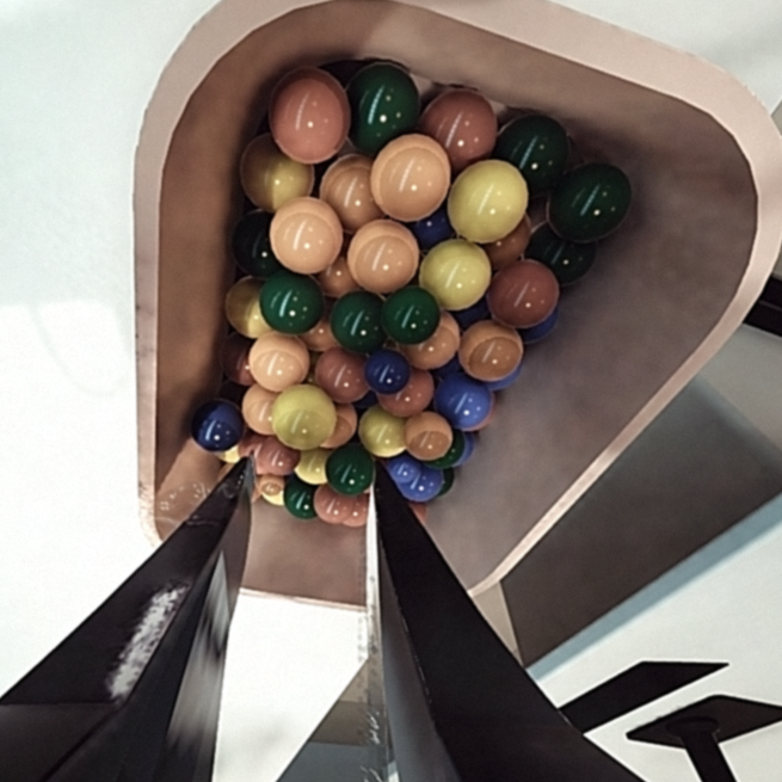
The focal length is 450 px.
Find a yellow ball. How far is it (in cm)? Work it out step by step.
Pixel: (290, 416)
Endpoints: (271, 417), (336, 417)
Apparent size = 336 - 271 = 65 px
Physical size ≈ 1.8 cm
Distance from the camera = focal length · physical size / apparent size = 450 · 1.8 / 65 = 12.5 cm
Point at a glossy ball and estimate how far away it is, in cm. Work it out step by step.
Pixel: (496, 352)
Endpoints: (490, 320), (490, 380)
Apparent size = 380 - 320 = 60 px
Physical size ≈ 1.6 cm
Distance from the camera = focal length · physical size / apparent size = 450 · 1.6 / 60 = 12.0 cm
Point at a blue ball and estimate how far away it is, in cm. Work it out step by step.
Pixel: (228, 431)
Endpoints: (189, 425), (245, 425)
Apparent size = 245 - 189 = 56 px
Physical size ≈ 1.6 cm
Distance from the camera = focal length · physical size / apparent size = 450 · 1.6 / 56 = 12.9 cm
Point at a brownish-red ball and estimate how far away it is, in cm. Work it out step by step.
Pixel: (529, 302)
Endpoints: (522, 260), (522, 328)
Apparent size = 328 - 260 = 68 px
Physical size ≈ 1.7 cm
Distance from the camera = focal length · physical size / apparent size = 450 · 1.7 / 68 = 11.2 cm
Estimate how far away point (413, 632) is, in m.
0.065
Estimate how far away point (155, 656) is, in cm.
6.2
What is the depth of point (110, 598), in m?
0.069
